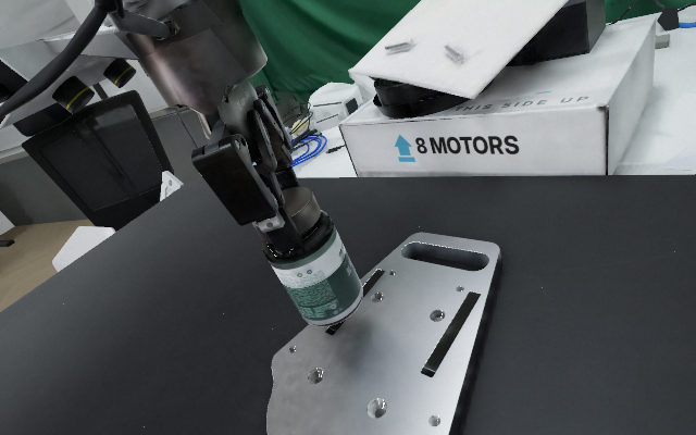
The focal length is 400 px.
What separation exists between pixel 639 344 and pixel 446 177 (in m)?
0.35

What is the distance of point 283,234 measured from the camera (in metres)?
0.30

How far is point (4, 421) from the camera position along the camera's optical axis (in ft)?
1.62

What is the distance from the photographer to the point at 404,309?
0.39 meters

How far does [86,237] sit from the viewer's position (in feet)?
4.22

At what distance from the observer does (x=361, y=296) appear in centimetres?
36.4

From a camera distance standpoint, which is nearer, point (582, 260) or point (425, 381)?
point (425, 381)

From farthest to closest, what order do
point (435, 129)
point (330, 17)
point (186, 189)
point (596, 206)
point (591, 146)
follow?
point (330, 17) → point (186, 189) → point (435, 129) → point (591, 146) → point (596, 206)

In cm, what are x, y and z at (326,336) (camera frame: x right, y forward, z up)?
(-2.1, 39.4, -11.8)

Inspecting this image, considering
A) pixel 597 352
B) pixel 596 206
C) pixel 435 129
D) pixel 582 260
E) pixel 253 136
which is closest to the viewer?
pixel 253 136

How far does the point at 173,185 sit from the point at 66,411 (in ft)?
3.12

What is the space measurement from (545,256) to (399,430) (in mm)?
235

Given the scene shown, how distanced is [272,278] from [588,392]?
0.38 metres

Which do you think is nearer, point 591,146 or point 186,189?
point 591,146

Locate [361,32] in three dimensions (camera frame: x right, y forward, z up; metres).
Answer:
(0.052, 1.533, 0.714)

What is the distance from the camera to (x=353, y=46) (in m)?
1.59

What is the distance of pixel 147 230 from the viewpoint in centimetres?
87.3

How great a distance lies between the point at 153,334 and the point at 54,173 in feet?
4.30

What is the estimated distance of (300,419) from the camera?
32.7 centimetres

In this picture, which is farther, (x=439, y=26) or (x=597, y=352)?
(x=439, y=26)

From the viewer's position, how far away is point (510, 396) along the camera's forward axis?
12.03 inches

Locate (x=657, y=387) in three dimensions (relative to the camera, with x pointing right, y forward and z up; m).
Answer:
(0.214, 0.276, -0.118)

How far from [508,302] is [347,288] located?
15.8 cm
